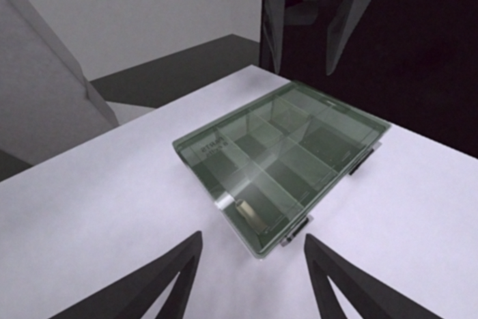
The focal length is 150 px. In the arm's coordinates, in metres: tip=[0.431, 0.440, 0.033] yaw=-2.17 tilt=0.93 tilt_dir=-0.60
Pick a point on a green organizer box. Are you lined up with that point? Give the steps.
Green organizer box: at (283, 179)
Going straight down, the gripper lands at: (251, 247)
Offset right in the image ≈ 0.026 m
Offset up in the image ≈ 0.046 m
Image right, in the arm's axes = (cos(yaw), sin(yaw)) = (cos(-2.17), sin(-2.17)) = (-0.564, -0.826)
Image up, in the arm's axes = (-sin(yaw), cos(yaw)) = (0.826, -0.564)
Move = offset right * image right + offset up * image up = 0.026 * (-0.564, -0.826) + 0.046 * (0.826, -0.564) = (0.023, -0.047) m
New position = tip + move = (0.431, 0.440) + (0.023, -0.047) = (0.454, 0.393) m
Distance to move = sqrt(0.023^2 + (-0.047)^2) = 0.052 m
Lined up (within 0.02 m)? 0.052 >= 0.02, so no
